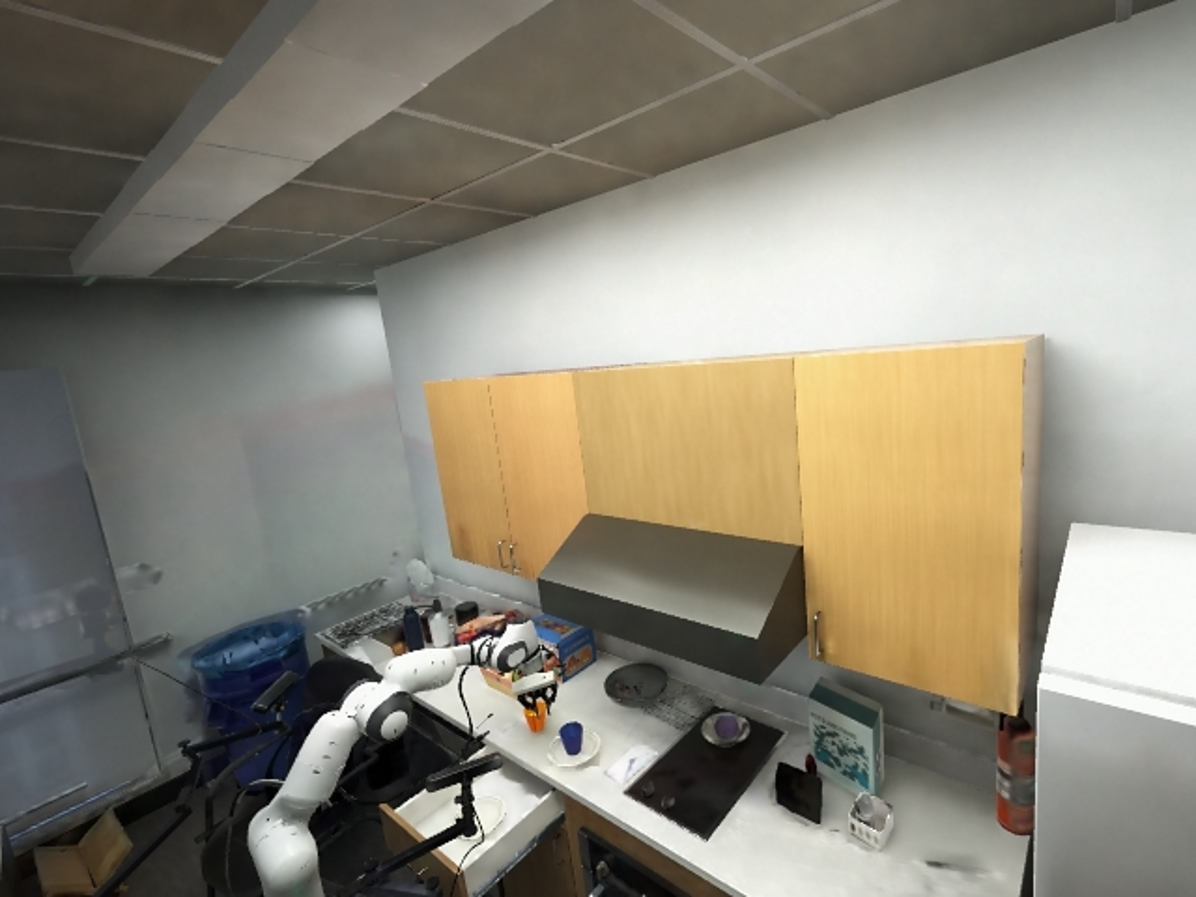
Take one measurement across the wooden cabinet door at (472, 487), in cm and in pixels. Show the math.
True size ~ 76.8 cm
Endpoints: (454, 379), (486, 568)
Size in pixels = sqrt((486 - 454)**2 + (568 - 379)**2) = 192 px
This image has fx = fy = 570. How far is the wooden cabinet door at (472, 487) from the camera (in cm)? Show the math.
Distance from the camera = focal length * true size / size in pixels = 570 * 76.8 / 192 = 228.0 cm
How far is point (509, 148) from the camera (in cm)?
151.4
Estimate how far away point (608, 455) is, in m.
1.745
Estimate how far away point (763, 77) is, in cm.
122.9
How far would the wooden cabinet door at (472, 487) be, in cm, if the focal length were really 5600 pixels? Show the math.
Distance from the camera = focal length * true size / size in pixels = 5600 * 76.8 / 192 = 2240.0 cm
